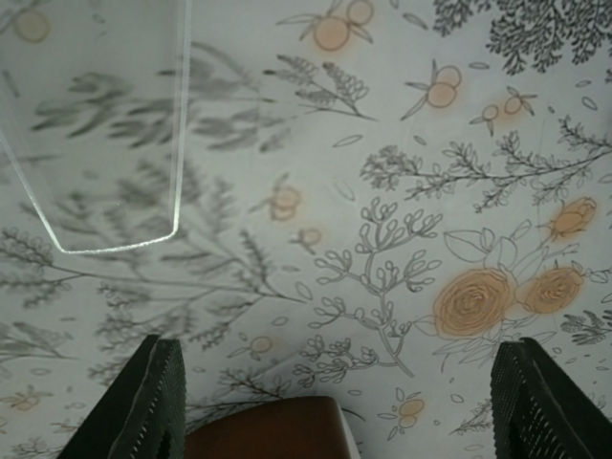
### Is the spot at 302,41 nearer the camera than the spot at 540,426 is? Return a boolean.
False

### In this picture, how far from the camera is the spot at 251,253 (cm)? Answer in a sentence.
By my estimate, the spot at 251,253 is 23.8 cm from the camera.

### What's the z-distance of the spot at 527,364 from the camera (cm)? Answer in a sentence.
In this image, the depth of the spot at 527,364 is roughly 10.2 cm.

### Ranking the spot at 494,414 and the spot at 233,190 by distance from the camera, which comes out farther? Answer in a sentence.
In this photo, of the spot at 494,414 and the spot at 233,190, the more distant one is the spot at 233,190.

### Find the depth of the spot at 460,160. Report lengths in cm. Answer in a sentence.
From the viewpoint of this photo, the spot at 460,160 is 23.9 cm away.

### I need the actual distance from the spot at 460,160 to the spot at 527,364, not the on-screen one. Report lengths in cm. Answer in a sentence.
A string stretched from the spot at 460,160 to the spot at 527,364 would measure 14.7 cm.

